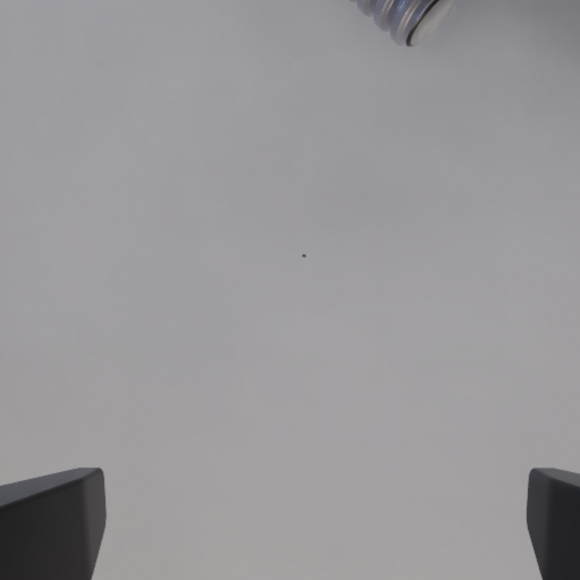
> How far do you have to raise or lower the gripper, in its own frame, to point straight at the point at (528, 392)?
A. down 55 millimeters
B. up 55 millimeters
A
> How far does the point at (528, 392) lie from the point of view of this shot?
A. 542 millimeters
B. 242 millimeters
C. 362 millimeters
C
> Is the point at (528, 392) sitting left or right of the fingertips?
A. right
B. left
A
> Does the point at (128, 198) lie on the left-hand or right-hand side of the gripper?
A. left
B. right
A
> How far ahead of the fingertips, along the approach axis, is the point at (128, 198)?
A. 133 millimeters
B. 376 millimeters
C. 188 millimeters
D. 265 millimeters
D
